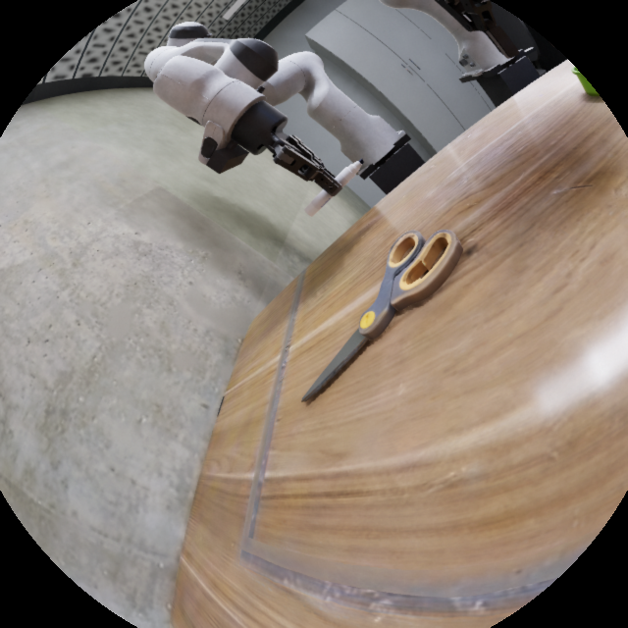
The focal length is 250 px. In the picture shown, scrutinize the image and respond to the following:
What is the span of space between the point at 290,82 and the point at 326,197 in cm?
38.2

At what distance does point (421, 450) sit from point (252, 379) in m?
0.321

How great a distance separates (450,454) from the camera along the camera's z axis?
0.103 metres

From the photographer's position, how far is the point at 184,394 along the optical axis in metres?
0.417

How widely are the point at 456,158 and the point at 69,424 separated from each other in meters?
0.715

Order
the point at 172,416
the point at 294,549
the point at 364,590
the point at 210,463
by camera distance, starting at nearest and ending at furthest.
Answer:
1. the point at 364,590
2. the point at 294,549
3. the point at 210,463
4. the point at 172,416

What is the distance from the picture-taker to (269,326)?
0.480 metres

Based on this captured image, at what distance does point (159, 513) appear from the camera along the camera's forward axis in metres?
0.256

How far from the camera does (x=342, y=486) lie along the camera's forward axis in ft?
0.470

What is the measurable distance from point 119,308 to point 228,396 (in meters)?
0.294

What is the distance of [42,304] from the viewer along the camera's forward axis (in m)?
0.270

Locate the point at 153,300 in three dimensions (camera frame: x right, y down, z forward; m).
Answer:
(-0.354, -0.029, 0.468)

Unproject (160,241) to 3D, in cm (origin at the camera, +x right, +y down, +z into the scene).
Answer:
(-40.9, -19.2, 55.5)

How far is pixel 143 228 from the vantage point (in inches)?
21.01

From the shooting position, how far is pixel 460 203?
20.8 centimetres

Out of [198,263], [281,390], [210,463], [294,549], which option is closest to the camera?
[294,549]

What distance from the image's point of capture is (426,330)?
0.170m

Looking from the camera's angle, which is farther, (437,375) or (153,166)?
(153,166)

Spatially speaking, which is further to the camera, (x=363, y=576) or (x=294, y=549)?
(x=294, y=549)

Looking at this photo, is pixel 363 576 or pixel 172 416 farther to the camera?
pixel 172 416

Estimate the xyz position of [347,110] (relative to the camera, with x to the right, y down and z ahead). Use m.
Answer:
(0.082, -0.493, 0.455)

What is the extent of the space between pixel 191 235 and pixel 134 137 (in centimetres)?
65.5

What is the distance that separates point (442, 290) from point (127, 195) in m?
0.821
